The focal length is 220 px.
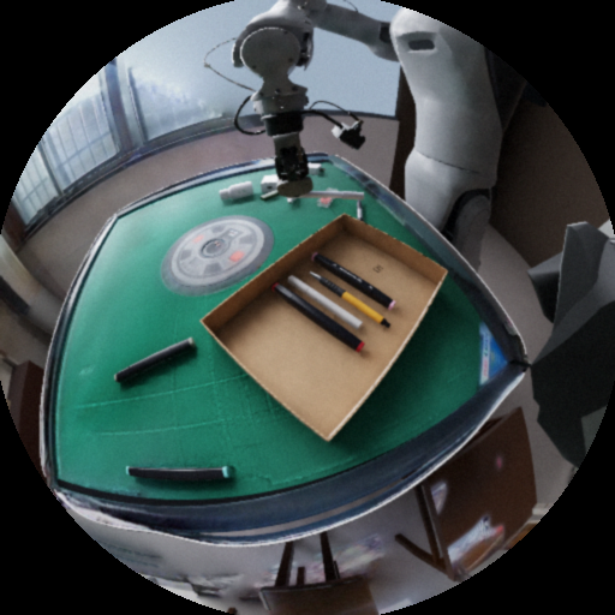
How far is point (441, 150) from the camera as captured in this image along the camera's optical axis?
12.31 inches

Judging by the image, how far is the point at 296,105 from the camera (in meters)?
0.200

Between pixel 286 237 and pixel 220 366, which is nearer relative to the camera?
pixel 220 366

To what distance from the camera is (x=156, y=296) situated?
32.8 cm

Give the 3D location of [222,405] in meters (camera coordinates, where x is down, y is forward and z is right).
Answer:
(0.118, 0.230, -0.102)

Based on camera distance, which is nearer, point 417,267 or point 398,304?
point 398,304

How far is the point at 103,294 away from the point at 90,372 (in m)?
0.190

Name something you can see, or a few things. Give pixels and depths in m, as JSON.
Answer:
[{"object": "black marker", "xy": [179, 348], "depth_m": 0.256}, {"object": "plain white pen", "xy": [330, 305], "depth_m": 0.295}, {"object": "brown cardboard tray", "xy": [323, 399], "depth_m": 0.234}, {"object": "brown furniture", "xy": [452, 503], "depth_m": 0.305}, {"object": "white marker", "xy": [316, 193], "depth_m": 0.349}]

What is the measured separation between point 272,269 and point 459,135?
0.458m

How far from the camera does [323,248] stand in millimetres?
382

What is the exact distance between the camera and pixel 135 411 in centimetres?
21.2

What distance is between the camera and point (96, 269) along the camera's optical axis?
389mm

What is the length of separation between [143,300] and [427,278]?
1.683 feet

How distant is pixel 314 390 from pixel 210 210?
0.499 m

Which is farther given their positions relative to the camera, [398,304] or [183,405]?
[398,304]

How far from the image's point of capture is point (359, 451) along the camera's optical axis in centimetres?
20.0

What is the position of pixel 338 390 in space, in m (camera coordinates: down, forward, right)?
(0.097, 0.239, 0.036)

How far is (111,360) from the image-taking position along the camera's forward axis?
252mm
